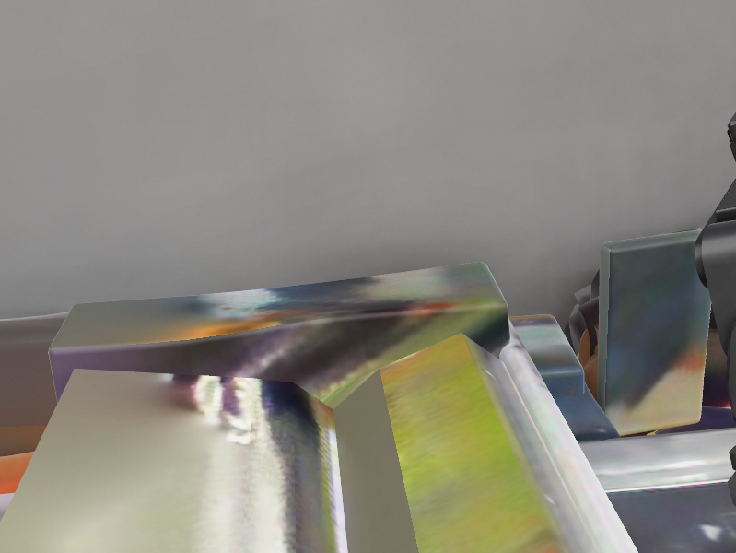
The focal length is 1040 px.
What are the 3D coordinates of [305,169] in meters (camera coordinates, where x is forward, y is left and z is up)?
(2.647, 0.160, 0.274)

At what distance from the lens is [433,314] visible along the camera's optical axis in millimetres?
998

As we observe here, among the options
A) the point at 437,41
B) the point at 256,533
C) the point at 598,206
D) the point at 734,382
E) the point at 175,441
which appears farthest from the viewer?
the point at 598,206

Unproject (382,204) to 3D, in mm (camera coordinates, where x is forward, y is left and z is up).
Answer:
(2692, -38, 187)

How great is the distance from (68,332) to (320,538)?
38.2 centimetres

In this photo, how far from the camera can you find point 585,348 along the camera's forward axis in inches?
94.91

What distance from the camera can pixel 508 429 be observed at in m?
0.804

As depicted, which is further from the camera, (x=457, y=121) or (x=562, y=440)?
(x=457, y=121)

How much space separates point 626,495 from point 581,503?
263 mm

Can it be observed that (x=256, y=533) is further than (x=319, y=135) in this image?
No

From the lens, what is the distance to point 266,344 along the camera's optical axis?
99.1 cm

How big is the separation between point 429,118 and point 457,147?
104 millimetres

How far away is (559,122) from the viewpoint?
2656 mm

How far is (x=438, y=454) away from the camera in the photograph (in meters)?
0.801

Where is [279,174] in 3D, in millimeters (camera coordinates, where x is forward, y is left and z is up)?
(2647, 226, 260)

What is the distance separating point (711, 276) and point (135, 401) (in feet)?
1.613

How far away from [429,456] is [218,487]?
0.163 meters

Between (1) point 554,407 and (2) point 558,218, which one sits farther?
(2) point 558,218

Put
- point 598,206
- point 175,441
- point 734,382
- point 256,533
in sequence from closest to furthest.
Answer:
1. point 256,533
2. point 734,382
3. point 175,441
4. point 598,206

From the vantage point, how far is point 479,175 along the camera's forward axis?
268.6cm

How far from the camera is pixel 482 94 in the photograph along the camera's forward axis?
2.618m

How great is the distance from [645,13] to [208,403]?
2.003m

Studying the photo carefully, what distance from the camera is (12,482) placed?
1.801 meters
